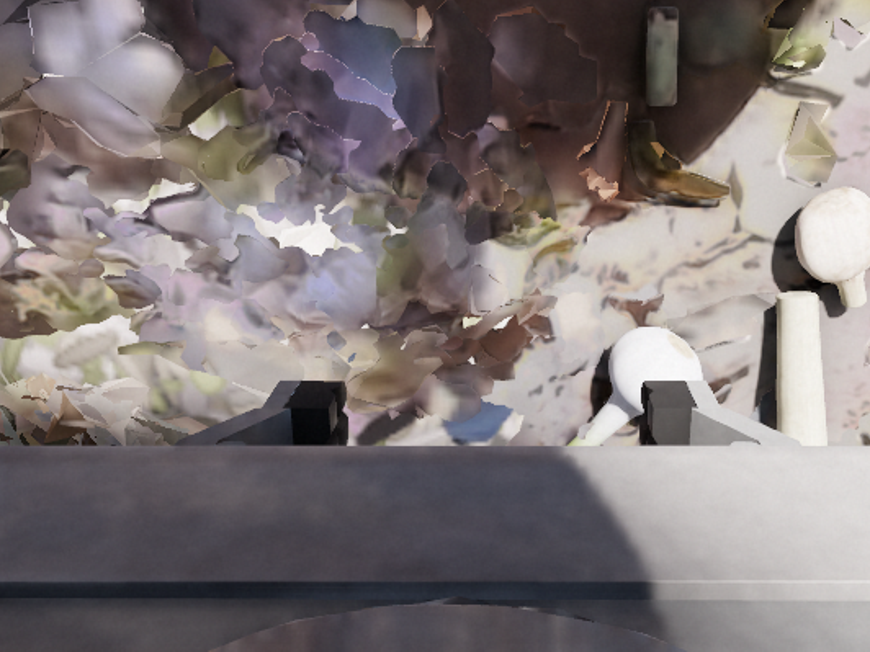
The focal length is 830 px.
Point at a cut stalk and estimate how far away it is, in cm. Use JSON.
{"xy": [661, 69], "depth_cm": 38.0}
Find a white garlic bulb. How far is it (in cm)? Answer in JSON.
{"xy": [825, 245], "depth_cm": 39.1}
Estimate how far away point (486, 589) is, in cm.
10.8
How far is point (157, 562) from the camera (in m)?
0.112
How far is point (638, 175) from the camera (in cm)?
39.7
